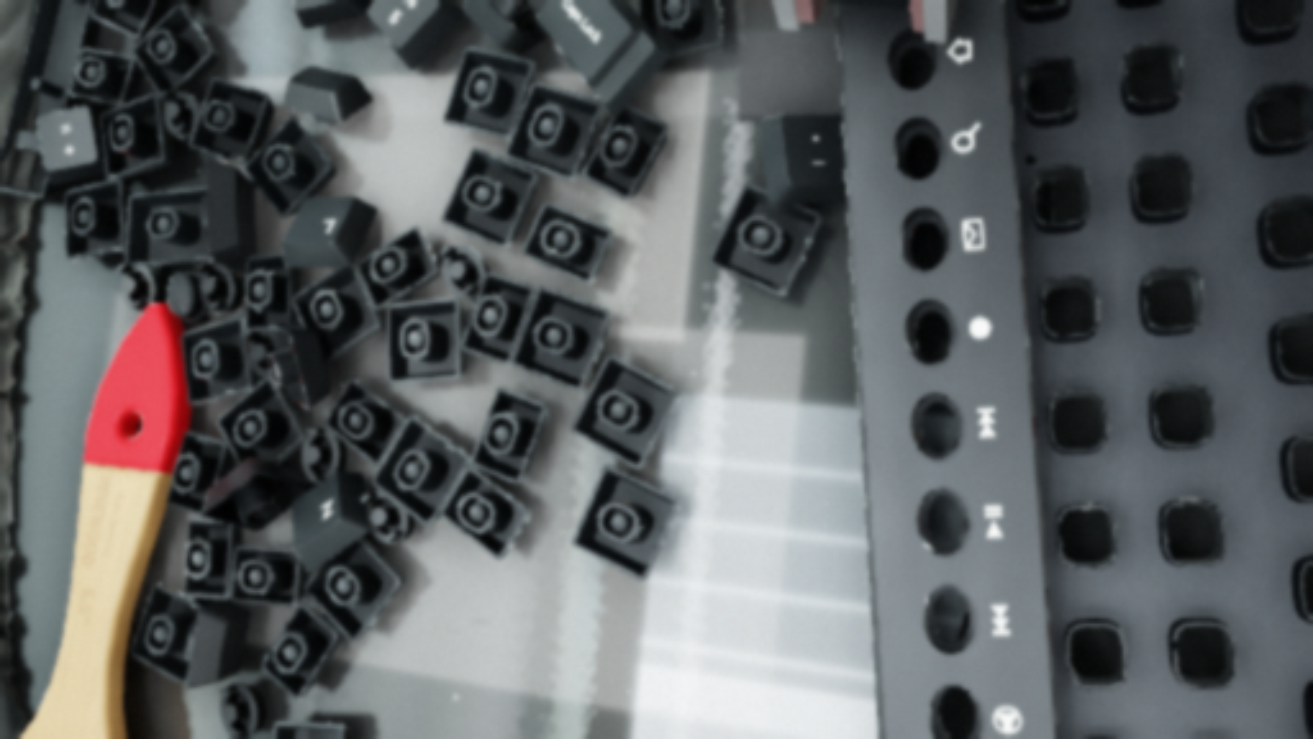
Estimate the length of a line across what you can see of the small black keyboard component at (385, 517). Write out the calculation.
Real size ≈ 1.3 cm
Endpoints: (364, 496), (406, 538)
Size in pixels = √((406 − 364)² + (538 − 496)²) = 59 px
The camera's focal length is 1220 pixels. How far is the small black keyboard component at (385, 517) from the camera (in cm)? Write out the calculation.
Distance = focal length × real size ÷ size in pixels = 1220 × 1.3 ÷ 59 = 26.9 cm
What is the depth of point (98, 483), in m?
0.283
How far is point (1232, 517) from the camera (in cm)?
20.1
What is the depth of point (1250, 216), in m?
0.205
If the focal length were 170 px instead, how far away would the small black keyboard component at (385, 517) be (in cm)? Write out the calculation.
Distance = focal length × real size ÷ size in pixels = 170 × 1.3 ÷ 59 = 3.7 cm
